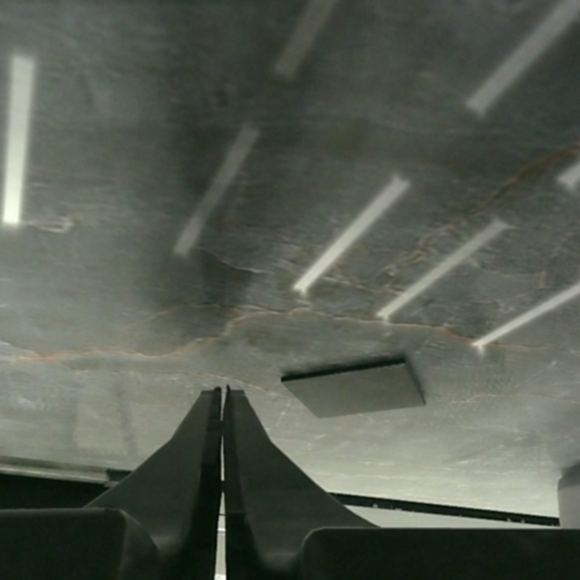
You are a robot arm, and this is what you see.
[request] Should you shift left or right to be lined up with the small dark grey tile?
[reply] right
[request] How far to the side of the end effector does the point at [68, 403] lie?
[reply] left 54 millimetres
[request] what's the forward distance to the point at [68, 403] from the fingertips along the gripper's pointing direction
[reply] 26 millimetres
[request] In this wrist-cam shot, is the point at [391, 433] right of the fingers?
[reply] yes
